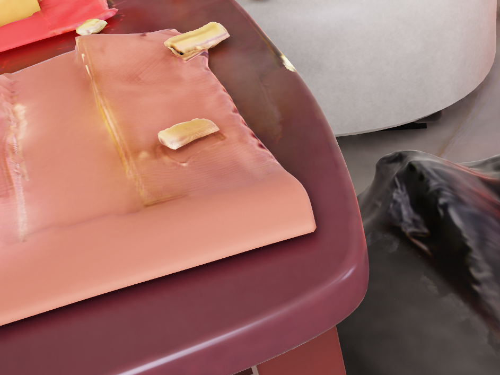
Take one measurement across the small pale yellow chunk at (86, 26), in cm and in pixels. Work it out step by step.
True span ≈ 1.9 cm
Endpoints: (75, 28), (105, 25)
Span in pixels = √((105 - 75)² + (28 - 25)²) = 30 px
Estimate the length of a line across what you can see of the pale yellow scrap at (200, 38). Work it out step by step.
True span ≈ 3.6 cm
Endpoints: (171, 50), (225, 29)
Span in pixels = √((225 - 171)² + (50 - 29)²) = 58 px
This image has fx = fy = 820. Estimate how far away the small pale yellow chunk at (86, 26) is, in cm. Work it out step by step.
Depth = focal length × true span / span in pixels = 820 × 1.9 / 30 = 51.9 cm
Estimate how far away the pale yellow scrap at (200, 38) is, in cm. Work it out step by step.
Depth = focal length × true span / span in pixels = 820 × 3.6 / 58 = 50.9 cm
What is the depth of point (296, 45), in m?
1.037
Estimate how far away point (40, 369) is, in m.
0.279
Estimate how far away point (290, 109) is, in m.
0.402
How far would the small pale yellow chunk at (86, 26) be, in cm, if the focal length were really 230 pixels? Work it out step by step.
Depth = focal length × true span / span in pixels = 230 × 1.9 / 30 = 14.6 cm
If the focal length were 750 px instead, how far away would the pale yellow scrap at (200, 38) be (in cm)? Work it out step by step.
Depth = focal length × true span / span in pixels = 750 × 3.6 / 58 = 46.6 cm
